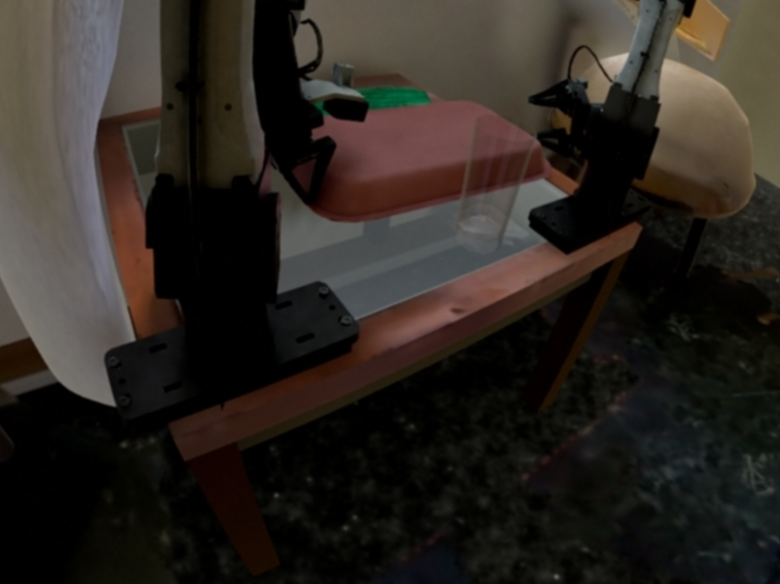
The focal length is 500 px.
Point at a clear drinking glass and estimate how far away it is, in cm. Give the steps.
Location: (497, 186)
Edge pixels: (466, 248), (509, 116)
Size in the image = sqrt((509 - 466)^2 + (248 - 116)^2) = 139 px
Real size: about 14.6 cm
Depth = focal length * real size / size in the image = 500 * 14.6 / 139 = 52.5 cm
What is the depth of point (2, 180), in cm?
38.3
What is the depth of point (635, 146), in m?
0.542
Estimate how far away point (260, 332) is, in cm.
32.3
